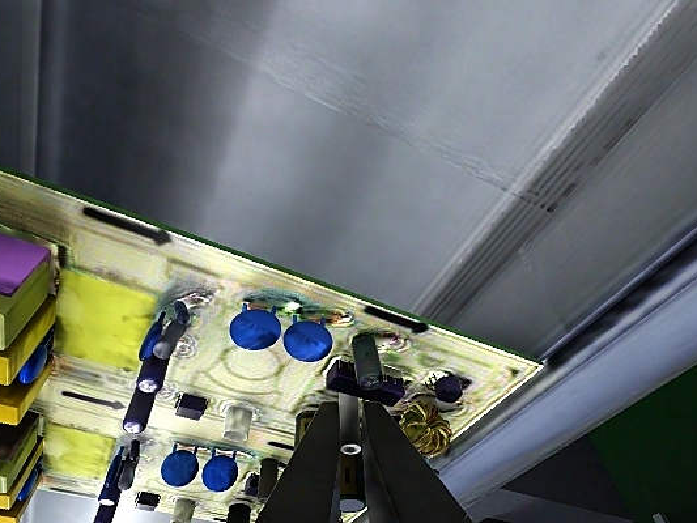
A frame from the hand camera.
Input: In terms of depth, which comes first from the camera: pixel 576,114 or pixel 502,500?
Output: pixel 576,114
Input: In terms of depth, which comes first from the camera: pixel 198,305 or pixel 513,323?
Output: pixel 198,305
Input: Depth of pixel 366,419 from the viewer? (Unit: mm)
Output: around 88 millimeters
Input: How far does pixel 658,341 lie from the point of view of this shot? (Unit: mm)
Output: around 92 millimeters
